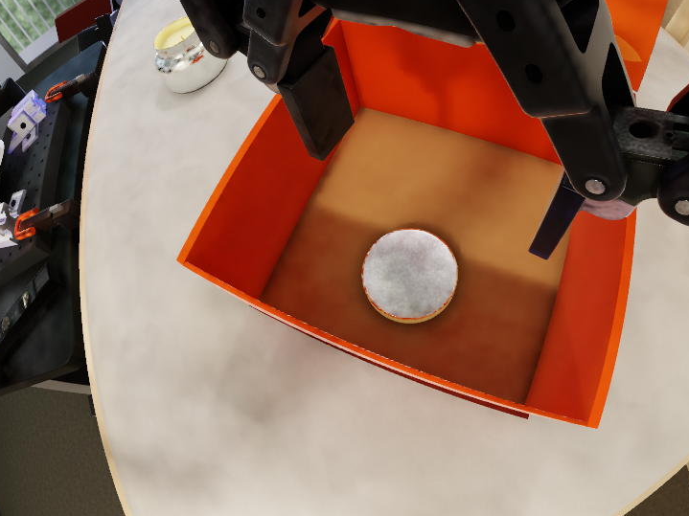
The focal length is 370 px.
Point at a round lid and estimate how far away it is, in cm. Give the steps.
Pixel: (404, 272)
Edge pixels: (361, 276), (458, 276)
Size in pixels = 458 - 361 = 97 px
Real size ≈ 6.3 cm
Distance = focal length × real size / size in pixels = 370 × 6.3 / 97 = 24.0 cm
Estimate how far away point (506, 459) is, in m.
0.19
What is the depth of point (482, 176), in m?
0.28
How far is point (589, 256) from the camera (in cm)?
19.8
